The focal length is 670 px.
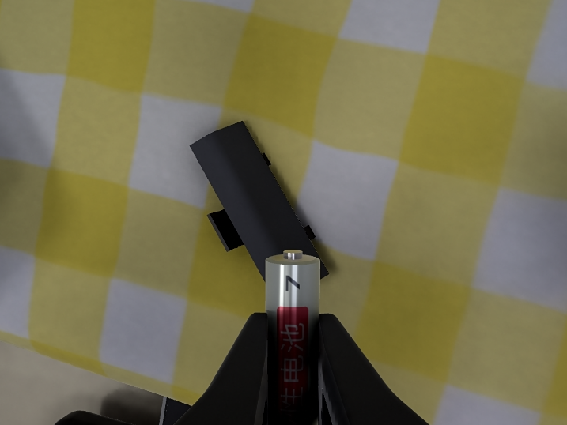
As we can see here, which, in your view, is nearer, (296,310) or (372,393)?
(372,393)

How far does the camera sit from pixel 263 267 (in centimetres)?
19.8

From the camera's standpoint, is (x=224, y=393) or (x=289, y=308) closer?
(x=224, y=393)

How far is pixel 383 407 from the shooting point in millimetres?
90

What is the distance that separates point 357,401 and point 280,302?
0.113 ft

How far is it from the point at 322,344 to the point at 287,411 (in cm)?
1.8

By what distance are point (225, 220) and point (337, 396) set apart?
0.384 ft

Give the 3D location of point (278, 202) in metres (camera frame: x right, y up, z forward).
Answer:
(-0.001, 0.003, 0.204)

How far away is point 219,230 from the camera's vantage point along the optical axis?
202mm

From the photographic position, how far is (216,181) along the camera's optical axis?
200 mm

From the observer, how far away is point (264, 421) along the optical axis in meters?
0.12

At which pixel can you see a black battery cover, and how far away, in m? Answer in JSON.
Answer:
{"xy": [251, 198], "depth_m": 0.200}

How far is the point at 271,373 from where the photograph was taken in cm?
12.6

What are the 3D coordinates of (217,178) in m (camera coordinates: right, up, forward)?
(-0.020, 0.010, 0.200)

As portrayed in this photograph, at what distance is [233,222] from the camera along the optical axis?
0.20m

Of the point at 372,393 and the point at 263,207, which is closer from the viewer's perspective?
the point at 372,393

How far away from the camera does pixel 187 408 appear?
2.145ft
